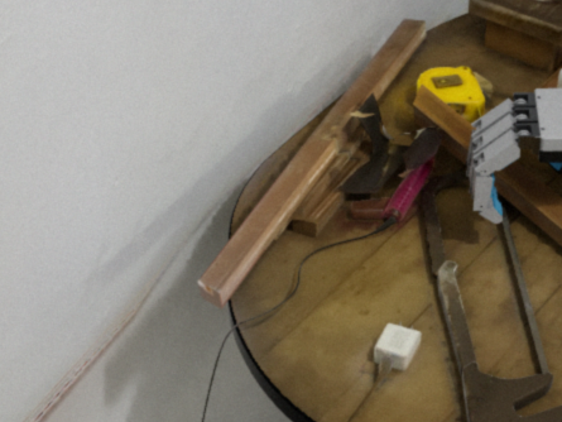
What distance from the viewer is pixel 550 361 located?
1.762m

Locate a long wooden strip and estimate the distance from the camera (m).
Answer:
(231, 260), 1.803 m

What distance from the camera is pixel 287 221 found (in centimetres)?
195.3

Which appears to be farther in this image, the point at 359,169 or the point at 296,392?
the point at 359,169

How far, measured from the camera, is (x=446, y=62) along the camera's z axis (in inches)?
89.66

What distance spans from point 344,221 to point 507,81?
1.380 ft

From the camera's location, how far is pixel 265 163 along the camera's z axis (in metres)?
2.076

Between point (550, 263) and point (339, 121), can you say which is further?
point (339, 121)

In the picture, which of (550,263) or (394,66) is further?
(394,66)

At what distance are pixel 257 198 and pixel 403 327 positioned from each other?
1.105 feet

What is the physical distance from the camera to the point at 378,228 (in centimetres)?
196.2

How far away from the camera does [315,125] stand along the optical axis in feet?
7.044

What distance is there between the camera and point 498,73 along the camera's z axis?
2252 mm

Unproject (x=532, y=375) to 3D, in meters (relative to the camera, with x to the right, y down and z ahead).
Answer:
(0.289, 0.189, 1.715)

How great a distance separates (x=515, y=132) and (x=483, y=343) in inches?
10.22

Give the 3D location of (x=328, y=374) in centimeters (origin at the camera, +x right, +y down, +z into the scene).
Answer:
(5.6, 19.1, 174.7)

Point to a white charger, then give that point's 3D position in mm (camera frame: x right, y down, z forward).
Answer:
(393, 339), at (132, 151, 1757)

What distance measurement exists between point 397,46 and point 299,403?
0.677m

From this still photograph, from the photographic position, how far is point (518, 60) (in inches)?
89.84
